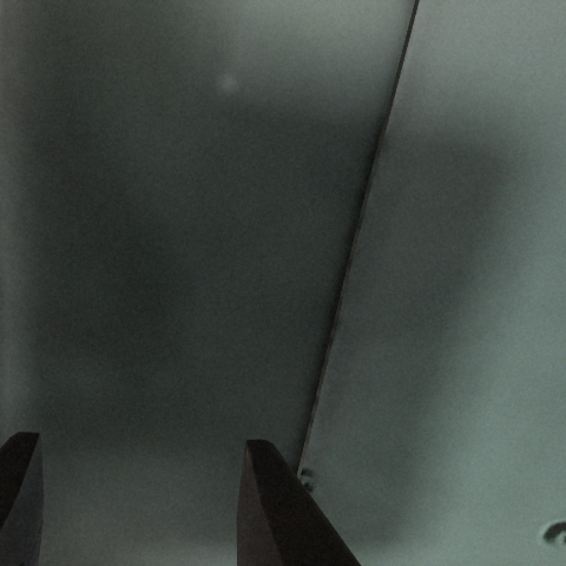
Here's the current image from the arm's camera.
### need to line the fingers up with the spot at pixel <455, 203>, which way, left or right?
The answer is right.

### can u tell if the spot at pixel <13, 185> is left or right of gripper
It's left for the spot at pixel <13, 185>.

